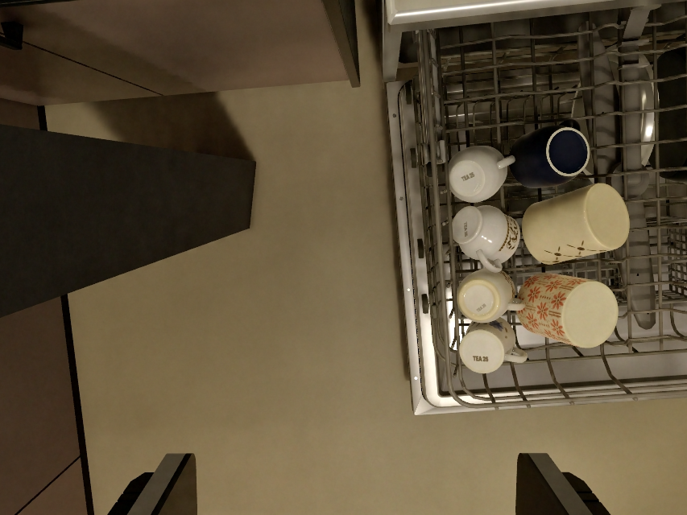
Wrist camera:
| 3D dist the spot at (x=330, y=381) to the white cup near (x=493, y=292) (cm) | 70.1 |
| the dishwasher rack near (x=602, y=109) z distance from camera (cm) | 83.9 |
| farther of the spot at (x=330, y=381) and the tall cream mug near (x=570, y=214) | spot at (x=330, y=381) |
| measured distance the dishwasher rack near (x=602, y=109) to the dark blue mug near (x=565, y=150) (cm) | 14.4 |
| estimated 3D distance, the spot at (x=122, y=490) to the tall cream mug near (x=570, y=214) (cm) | 118.8 |
